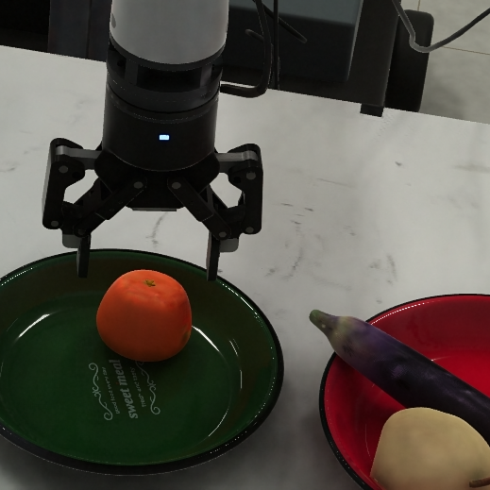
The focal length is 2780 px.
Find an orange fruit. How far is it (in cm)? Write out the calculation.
Position in the image: (158, 306)
Edge pixels: (96, 315), (191, 315)
Size in pixels = 191 − 96 = 95 px
True size ≈ 6.6 cm
Distance = focal length × true size ÷ size in pixels = 2780 × 6.6 ÷ 95 = 193.1 cm
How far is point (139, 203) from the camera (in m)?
1.863
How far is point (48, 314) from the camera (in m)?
1.965
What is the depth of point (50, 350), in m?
1.938
